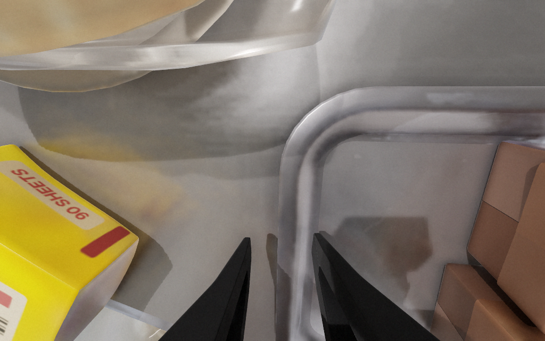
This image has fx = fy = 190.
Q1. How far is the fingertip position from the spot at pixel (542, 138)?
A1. Distance from the fingertips to the spot at pixel (542, 138): 134 mm.

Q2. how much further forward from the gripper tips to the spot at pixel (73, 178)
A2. Only counting the approach direction, the spot at pixel (73, 178) is forward of the fingertip plane by 42 mm.

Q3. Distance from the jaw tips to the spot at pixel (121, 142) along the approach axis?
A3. Along the gripper's pointing direction, the spot at pixel (121, 142) lies ahead of the fingertips by 43 mm.

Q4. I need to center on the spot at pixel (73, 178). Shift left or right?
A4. Relative to my fingers, the spot at pixel (73, 178) is on my left.

